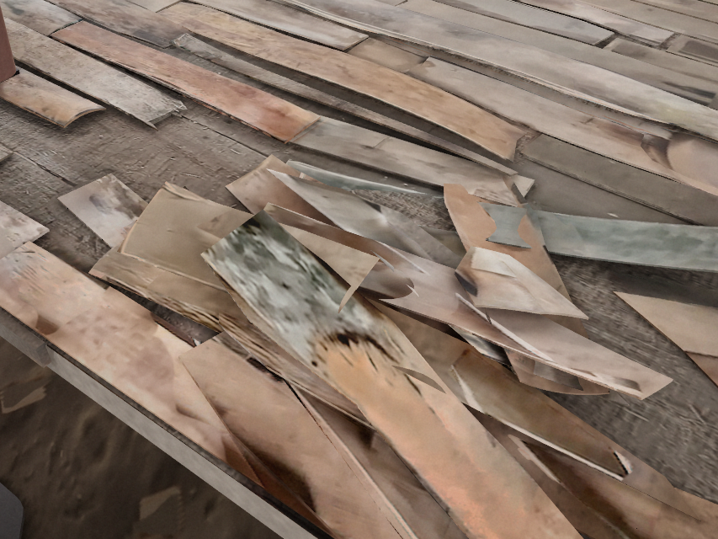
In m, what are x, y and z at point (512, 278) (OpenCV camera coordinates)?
(0.156, 0.009, 0.769)

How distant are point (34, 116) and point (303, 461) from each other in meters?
0.71

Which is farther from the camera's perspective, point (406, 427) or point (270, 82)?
point (270, 82)

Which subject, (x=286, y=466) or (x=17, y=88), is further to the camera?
(x=17, y=88)

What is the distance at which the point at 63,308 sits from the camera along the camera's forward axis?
2.565ft

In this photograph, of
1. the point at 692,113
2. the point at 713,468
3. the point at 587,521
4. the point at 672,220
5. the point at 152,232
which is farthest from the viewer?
the point at 692,113

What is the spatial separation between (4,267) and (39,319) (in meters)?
0.09

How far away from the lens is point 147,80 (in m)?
1.14

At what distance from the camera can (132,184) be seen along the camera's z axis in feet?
3.15

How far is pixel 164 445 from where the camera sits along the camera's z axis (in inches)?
28.19

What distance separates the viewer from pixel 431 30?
121.5 centimetres

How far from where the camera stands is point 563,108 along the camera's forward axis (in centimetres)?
109.5

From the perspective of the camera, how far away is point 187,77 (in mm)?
1132

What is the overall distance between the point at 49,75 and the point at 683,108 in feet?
3.08

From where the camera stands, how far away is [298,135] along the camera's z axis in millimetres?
1040

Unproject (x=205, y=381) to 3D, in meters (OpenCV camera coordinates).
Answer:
(-0.146, 0.107, 0.717)

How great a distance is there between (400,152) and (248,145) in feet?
0.68
